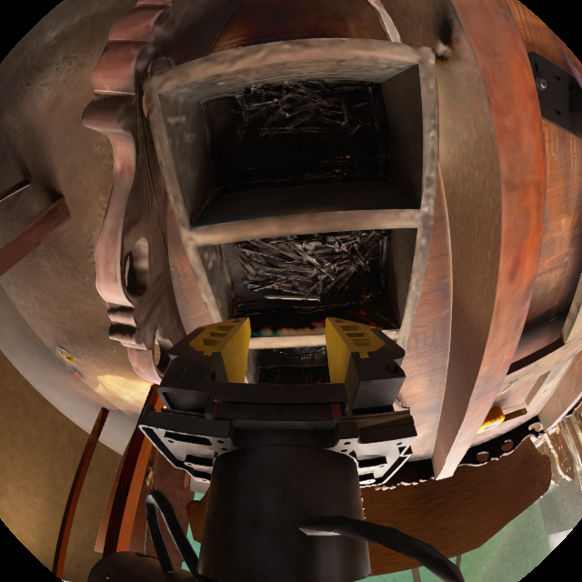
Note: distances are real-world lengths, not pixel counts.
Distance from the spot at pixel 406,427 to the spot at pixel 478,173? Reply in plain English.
They're about 17.0 centimetres apart.
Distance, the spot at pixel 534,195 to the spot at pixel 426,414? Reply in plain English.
Somewhere around 49.7 centimetres.
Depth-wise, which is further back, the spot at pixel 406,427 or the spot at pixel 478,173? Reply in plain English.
The spot at pixel 478,173 is further away.
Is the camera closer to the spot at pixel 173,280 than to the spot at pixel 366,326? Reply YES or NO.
NO
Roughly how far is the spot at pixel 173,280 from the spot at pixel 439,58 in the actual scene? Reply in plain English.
It's about 32.8 centimetres.
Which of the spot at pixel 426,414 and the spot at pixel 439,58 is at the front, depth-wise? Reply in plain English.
Looks like the spot at pixel 439,58.
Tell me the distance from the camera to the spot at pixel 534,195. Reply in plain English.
11.0 centimetres from the camera.
